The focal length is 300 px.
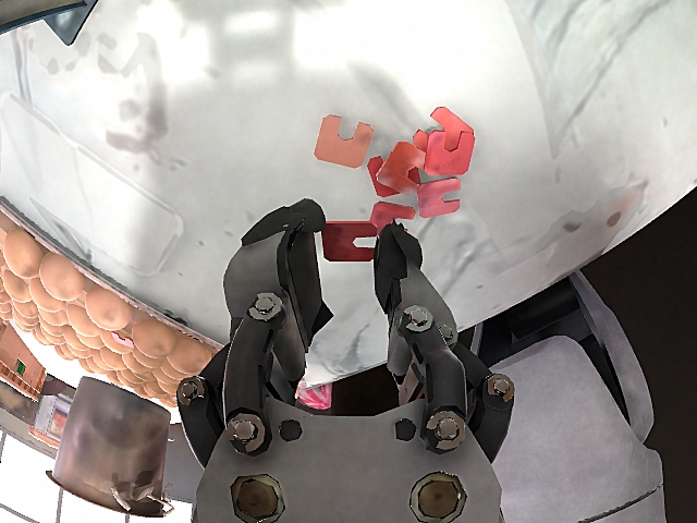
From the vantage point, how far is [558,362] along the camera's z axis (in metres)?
0.234

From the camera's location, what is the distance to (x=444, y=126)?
0.120 metres

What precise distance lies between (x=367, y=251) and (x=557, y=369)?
0.243m

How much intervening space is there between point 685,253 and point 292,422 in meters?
1.142

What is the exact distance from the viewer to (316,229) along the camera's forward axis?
0.291 feet

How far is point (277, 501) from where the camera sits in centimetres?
4.9

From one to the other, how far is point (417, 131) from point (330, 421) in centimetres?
11.8

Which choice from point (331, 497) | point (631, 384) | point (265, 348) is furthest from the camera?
point (631, 384)

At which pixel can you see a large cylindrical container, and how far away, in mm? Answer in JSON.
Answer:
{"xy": [98, 438], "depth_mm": 403}

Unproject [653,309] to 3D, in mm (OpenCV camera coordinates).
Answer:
(896, 142, 546)

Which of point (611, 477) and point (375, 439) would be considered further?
point (611, 477)

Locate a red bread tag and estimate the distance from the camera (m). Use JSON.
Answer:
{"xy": [339, 244], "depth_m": 0.129}

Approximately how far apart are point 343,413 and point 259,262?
141.6 cm

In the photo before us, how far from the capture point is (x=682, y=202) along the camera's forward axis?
1.779 feet

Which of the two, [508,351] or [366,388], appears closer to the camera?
[508,351]

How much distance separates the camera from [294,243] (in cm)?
8.6

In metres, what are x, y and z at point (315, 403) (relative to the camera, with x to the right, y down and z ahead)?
(-0.207, 0.884, 1.721)

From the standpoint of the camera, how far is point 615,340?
0.233 meters

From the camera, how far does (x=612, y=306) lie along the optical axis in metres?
0.666
